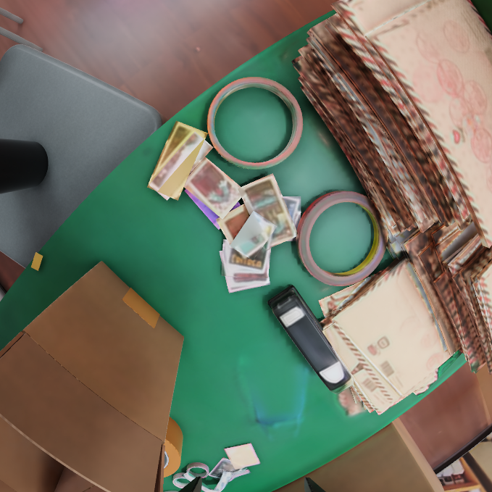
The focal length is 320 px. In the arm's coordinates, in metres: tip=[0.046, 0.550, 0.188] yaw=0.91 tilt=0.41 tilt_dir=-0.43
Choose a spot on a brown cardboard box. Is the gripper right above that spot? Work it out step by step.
Brown cardboard box: pixel (96, 384)
Where the gripper would land: (235, 318)
Offset right in the image ≈ -0.097 m
Offset up in the image ≈ 0.026 m (measured parallel to the ground, though from here the point appears below the landing spot)
Image right, in the arm's axes = (cos(yaw), sin(yaw)) = (cos(0.91), sin(0.91)) = (0.614, 0.790)
Image up, in the arm's axes = (-sin(yaw), cos(yaw)) = (-0.790, 0.614)
Move = offset right × image right + offset up × image up = -0.097 × (0.614, 0.790) + 0.026 × (-0.790, 0.614) = (-0.080, -0.061) m
Goal = tip + move = (0.046, 0.550) + (-0.080, -0.061) = (-0.034, 0.489) m
Length of the move = √((-0.080)² + (-0.061)²) = 0.101 m
Lined up (within 0.02 m)? 0.101 ≥ 0.02, so no
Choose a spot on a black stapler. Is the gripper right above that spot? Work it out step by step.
Black stapler: pixel (314, 351)
Where the gripper would land: (235, 318)
Offset right in the image ≈ 0.076 m
Offset up in the image ≈ -0.019 m
Image right, in the arm's axes = (cos(yaw), sin(yaw)) = (cos(0.91), sin(0.91)) = (0.614, 0.790)
Image up, in the arm's axes = (-sin(yaw), cos(yaw)) = (-0.790, 0.614)
Move = offset right × image right + offset up × image up = 0.076 × (0.614, 0.790) + (-0.019) × (-0.790, 0.614) = (0.062, 0.048) m
Goal = tip + move = (0.046, 0.550) + (0.062, 0.048) = (0.108, 0.598) m
Length of the move = √(0.062² + 0.048²) = 0.078 m
Lined up (within 0.02 m)? 0.078 ≥ 0.02, so no
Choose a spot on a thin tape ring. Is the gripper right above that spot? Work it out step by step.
Thin tape ring: pixel (303, 256)
Where the gripper would land: (235, 318)
Offset right in the image ≈ 0.067 m
Offset up in the image ≈ 0.072 m
Image right, in the arm's axes = (cos(yaw), sin(yaw)) = (cos(0.91), sin(0.91)) = (0.614, 0.790)
Image up, in the arm's axes = (-sin(yaw), cos(yaw)) = (-0.790, 0.614)
Move = offset right × image right + offset up × image up = 0.067 × (0.614, 0.790) + 0.072 × (-0.790, 0.614) = (-0.016, 0.097) m
Goal = tip + move = (0.046, 0.550) + (-0.016, 0.097) = (0.030, 0.647) m
Length of the move = √((-0.016)² + 0.097²) = 0.098 m
Lined up (within 0.02 m)? 0.098 ≥ 0.02, so no
